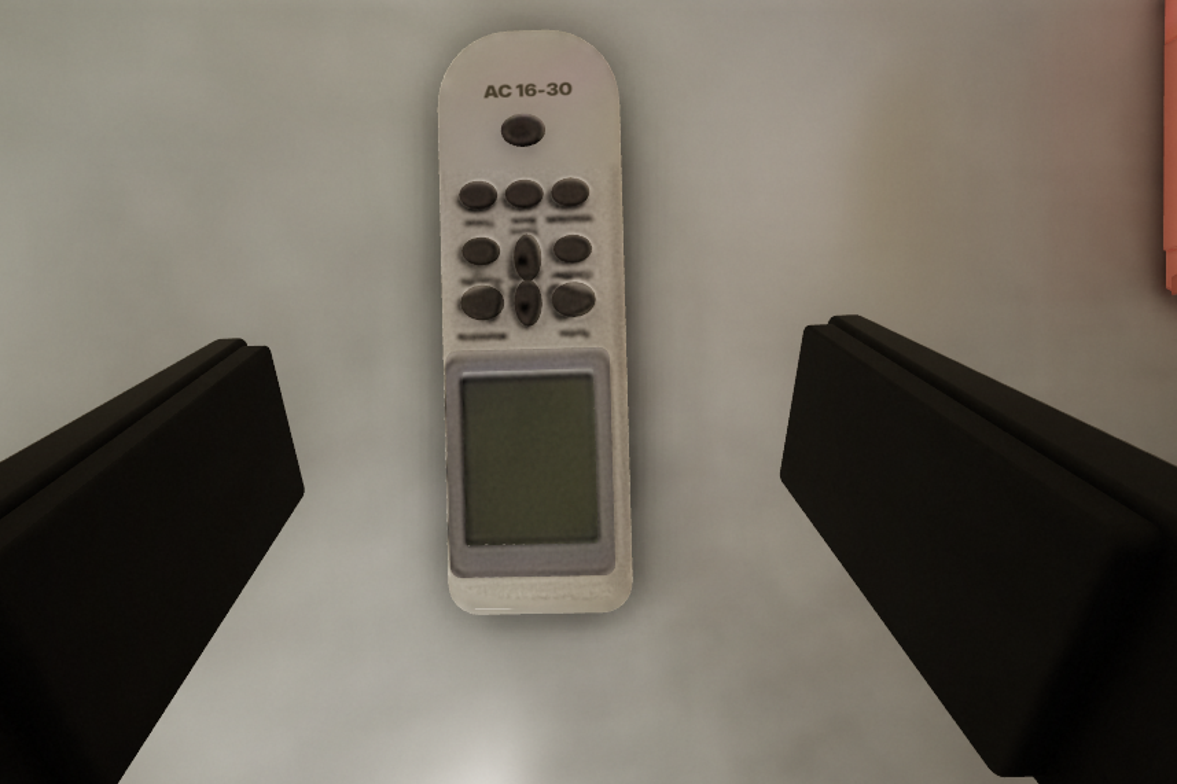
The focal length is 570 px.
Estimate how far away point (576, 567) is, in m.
0.125
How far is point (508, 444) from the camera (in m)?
0.125
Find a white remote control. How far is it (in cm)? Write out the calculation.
Position in the image: (555, 470)
Edges: (528, 30), (541, 613)
Apparent size = sqrt((541 - 528)^2 + (613 - 30)^2) = 583 px
Real size: about 13.0 cm
Depth = focal length * real size / apparent size = 570 * 13.0 / 583 = 12.7 cm
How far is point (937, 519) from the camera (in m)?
0.047
